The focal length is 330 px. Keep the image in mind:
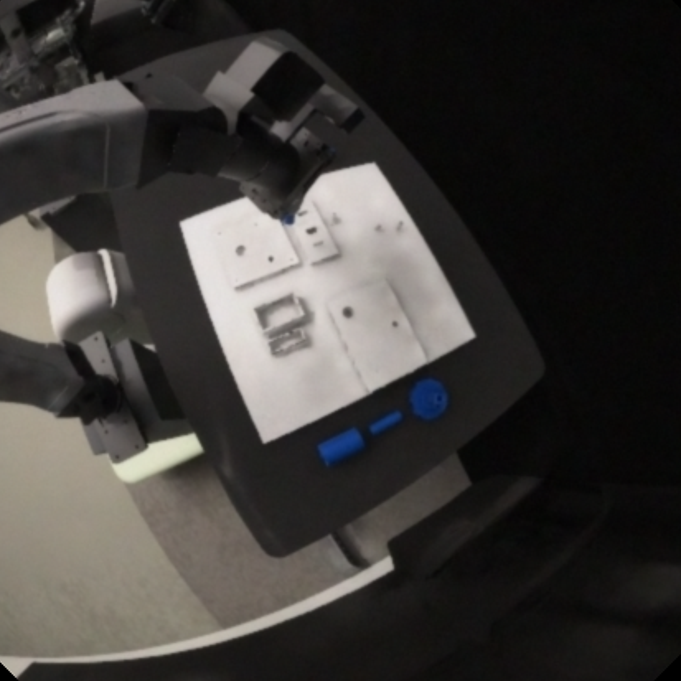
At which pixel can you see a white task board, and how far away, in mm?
(328, 342), 479 mm

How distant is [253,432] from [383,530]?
1193 millimetres

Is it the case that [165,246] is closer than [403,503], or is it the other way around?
[165,246]

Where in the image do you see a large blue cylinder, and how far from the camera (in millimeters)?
[332, 452], 420 millimeters

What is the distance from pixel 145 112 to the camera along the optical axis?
0.122m

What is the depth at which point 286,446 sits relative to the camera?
443mm

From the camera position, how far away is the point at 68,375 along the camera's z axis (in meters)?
0.251

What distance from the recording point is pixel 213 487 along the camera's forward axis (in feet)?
4.050

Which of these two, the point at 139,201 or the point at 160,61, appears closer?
the point at 139,201

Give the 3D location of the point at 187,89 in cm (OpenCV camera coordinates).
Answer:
(-9.9, -16.2, 15.0)

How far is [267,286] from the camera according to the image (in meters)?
0.481

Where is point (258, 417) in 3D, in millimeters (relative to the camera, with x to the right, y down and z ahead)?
(-115, 109, 438)

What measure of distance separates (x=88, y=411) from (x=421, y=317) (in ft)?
1.630

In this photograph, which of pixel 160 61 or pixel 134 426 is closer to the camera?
pixel 134 426

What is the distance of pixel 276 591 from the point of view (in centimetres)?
116.7

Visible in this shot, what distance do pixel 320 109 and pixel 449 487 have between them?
5.195ft

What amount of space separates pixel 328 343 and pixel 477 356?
258 millimetres

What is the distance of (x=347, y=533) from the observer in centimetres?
128.8

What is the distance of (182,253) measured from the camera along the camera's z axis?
474mm
